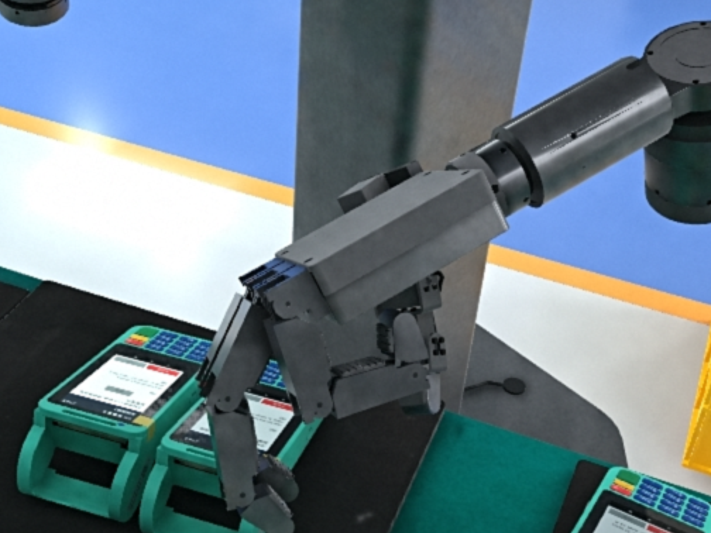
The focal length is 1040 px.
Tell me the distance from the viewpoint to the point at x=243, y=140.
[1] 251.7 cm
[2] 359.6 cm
1
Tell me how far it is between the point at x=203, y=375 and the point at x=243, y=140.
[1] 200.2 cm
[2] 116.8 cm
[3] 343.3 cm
1
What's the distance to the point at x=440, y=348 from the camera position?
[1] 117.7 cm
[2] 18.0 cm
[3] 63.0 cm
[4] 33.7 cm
3
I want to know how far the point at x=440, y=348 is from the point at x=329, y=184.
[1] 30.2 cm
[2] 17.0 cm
1
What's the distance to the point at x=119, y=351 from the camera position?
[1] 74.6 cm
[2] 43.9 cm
1
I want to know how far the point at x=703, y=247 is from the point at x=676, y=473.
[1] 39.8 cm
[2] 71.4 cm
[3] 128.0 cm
2
